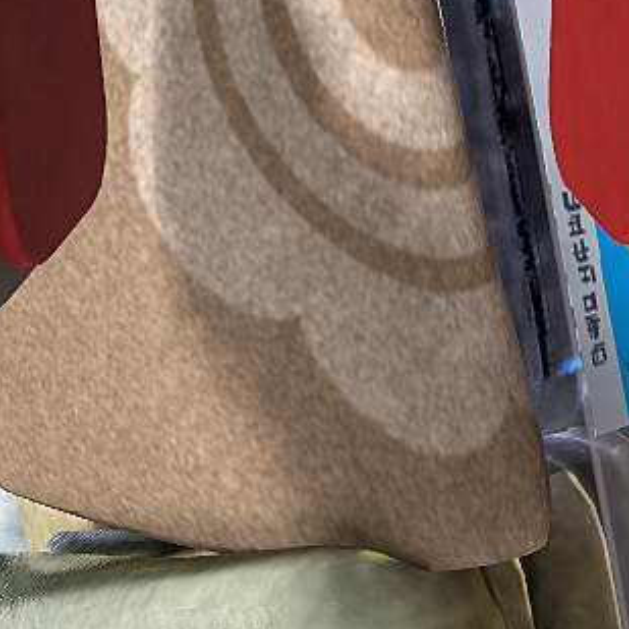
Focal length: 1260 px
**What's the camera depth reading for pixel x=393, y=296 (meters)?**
0.165 m

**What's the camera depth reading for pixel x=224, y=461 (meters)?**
0.192 m

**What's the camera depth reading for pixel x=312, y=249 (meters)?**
0.169 m

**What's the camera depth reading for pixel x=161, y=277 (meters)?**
0.191 m

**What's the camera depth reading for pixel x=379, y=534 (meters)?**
0.173 m

